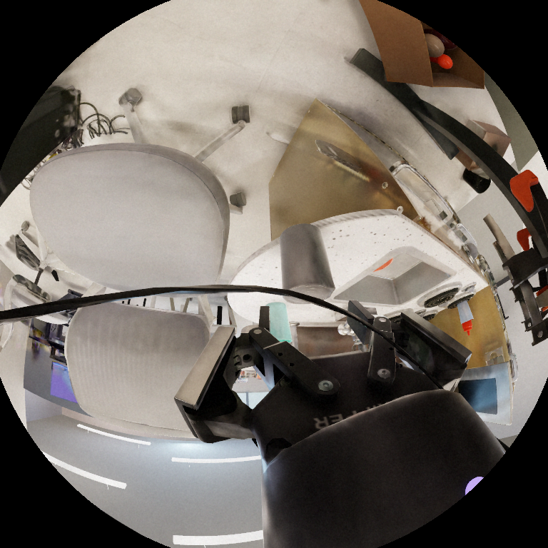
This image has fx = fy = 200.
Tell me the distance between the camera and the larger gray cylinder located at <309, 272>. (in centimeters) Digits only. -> 15.1
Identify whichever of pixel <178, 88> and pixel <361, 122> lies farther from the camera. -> pixel <361, 122>
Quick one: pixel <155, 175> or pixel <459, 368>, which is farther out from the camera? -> pixel <155, 175>
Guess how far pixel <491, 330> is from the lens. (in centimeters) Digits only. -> 36.0
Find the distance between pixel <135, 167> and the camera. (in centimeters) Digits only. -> 19.7
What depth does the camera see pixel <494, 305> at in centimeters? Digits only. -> 36.6
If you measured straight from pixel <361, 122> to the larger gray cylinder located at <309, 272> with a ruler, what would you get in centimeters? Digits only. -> 68.5
